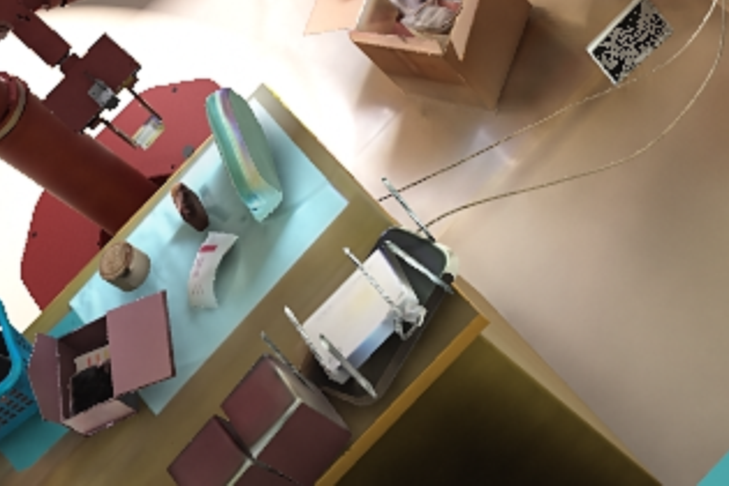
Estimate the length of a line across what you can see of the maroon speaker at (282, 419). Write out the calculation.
Actual span ≈ 16.9 cm
Opposite edges: (238, 382), (331, 460)
Apparent span = √((331 - 238)² + (460 - 382)²) = 121 px
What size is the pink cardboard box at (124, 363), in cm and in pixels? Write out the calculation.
Actual span ≈ 21.6 cm
Opposite edges: (35, 395), (173, 346)
Apparent span = √((173 - 35)² + (395 - 346)²) = 146 px
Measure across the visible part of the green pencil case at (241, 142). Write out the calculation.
Actual span ≈ 20.4 cm
Opposite edges: (221, 88), (268, 214)
Apparent span = √((268 - 221)² + (214 - 88)²) = 134 px
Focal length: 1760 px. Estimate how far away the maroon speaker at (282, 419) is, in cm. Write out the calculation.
Distance = focal length · actual span / apparent span = 1760 · 16.9 / 121 = 245.8 cm
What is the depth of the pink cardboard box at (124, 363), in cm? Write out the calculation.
Distance = focal length · actual span / apparent span = 1760 · 21.6 / 146 = 260.4 cm
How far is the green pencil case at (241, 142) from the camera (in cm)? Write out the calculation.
Distance = focal length · actual span / apparent span = 1760 · 20.4 / 134 = 267.9 cm
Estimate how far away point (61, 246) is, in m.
3.53
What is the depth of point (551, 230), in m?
3.27
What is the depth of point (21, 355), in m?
2.64
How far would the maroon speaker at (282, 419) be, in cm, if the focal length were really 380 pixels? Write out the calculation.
Distance = focal length · actual span / apparent span = 380 · 16.9 / 121 = 53.1 cm
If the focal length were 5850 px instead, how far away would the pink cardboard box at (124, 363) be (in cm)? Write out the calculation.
Distance = focal length · actual span / apparent span = 5850 · 21.6 / 146 = 865.5 cm
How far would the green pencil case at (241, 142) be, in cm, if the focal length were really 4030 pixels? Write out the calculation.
Distance = focal length · actual span / apparent span = 4030 · 20.4 / 134 = 613.5 cm
